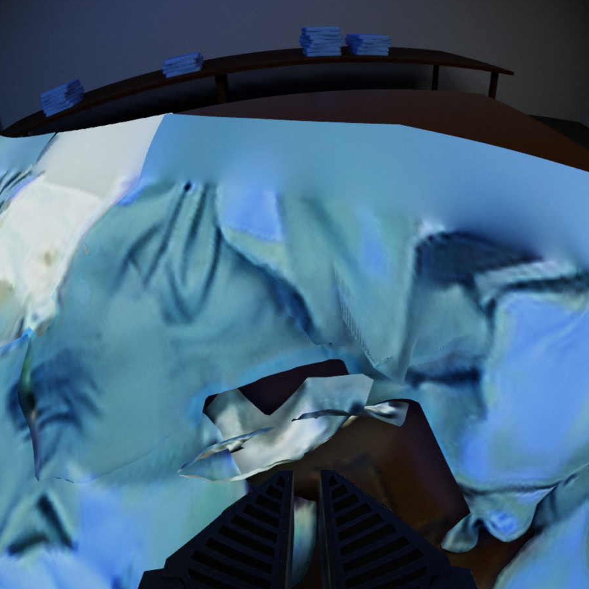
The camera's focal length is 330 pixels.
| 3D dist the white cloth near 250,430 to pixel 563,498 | 245 millimeters |
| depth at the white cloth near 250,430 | 233 millimeters |
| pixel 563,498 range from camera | 153 millimeters |
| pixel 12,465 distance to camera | 142 millimeters |
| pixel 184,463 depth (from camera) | 197 millimeters |
